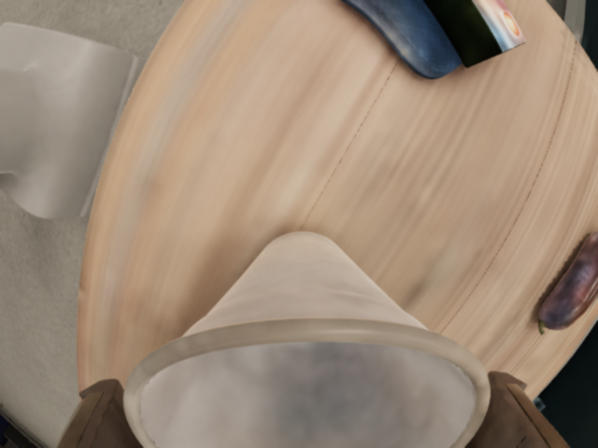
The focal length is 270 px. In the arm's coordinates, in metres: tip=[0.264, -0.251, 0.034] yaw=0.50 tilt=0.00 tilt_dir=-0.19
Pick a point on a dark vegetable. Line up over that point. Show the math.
Dark vegetable: at (578, 286)
Spot straight below the gripper: (302, 280)
Offset right in the picture ≈ 0.263 m
Offset up in the picture ≈ -0.016 m
Picture right, in the arm's axes = (cos(yaw), sin(yaw)) = (cos(0.50), sin(0.50)) = (0.878, 0.479)
Picture up, in the arm's axes = (-sin(yaw), cos(yaw)) = (-0.479, 0.878)
Move = offset right × picture right + offset up × picture up = 0.263 × (0.878, 0.479) + (-0.016) × (-0.479, 0.878) = (0.239, 0.112) m
New position = tip + move = (0.264, -0.251) + (0.239, 0.112) = (0.503, -0.139) m
Length of the move = √(0.239² + 0.112²) = 0.264 m
Lined up before the move (within 0.02 m)? 0.264 ≥ 0.02, so no
